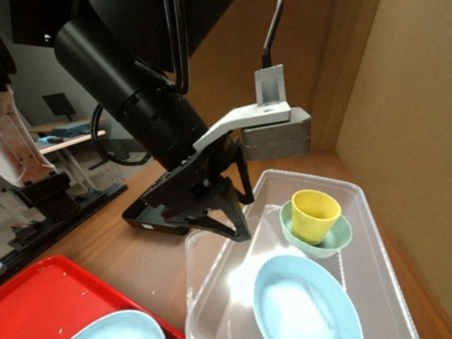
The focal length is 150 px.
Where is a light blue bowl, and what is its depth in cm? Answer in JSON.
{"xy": [288, 287], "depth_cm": 23.2}
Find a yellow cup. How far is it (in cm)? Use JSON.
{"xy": [310, 223], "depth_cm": 24.7}
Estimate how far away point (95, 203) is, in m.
0.46
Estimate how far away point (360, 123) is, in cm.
44.0
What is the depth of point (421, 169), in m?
0.25
